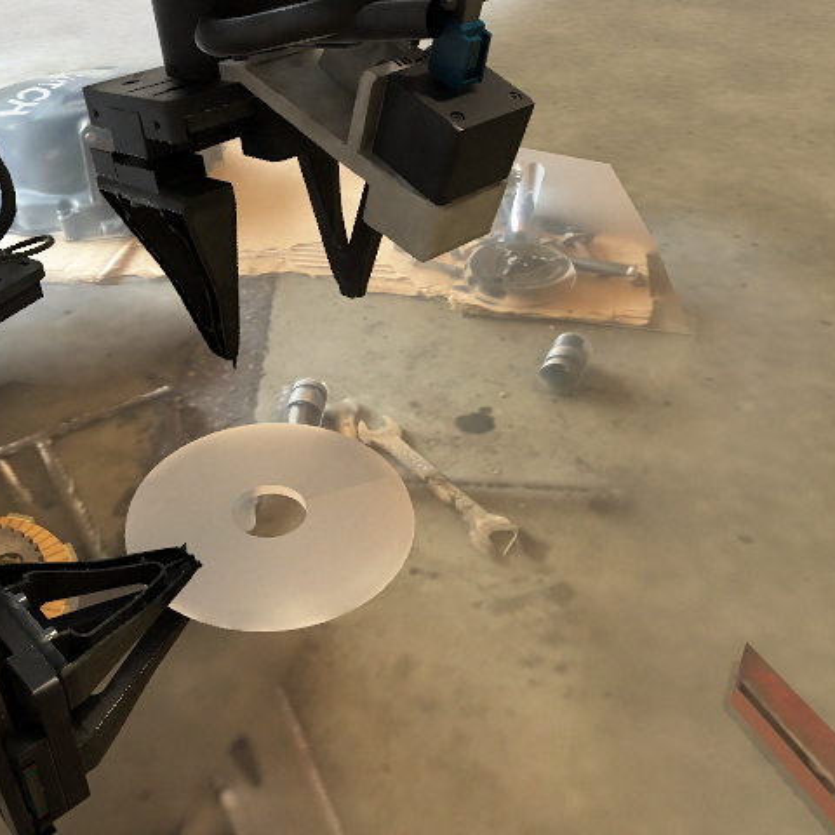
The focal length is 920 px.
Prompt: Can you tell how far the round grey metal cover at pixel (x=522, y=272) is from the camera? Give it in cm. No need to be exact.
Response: Its depth is about 72 centimetres.

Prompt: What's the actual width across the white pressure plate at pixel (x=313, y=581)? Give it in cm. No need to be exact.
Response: Somewhere near 12 centimetres.

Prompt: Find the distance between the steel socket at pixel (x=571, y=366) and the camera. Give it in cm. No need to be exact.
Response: Around 61 centimetres.

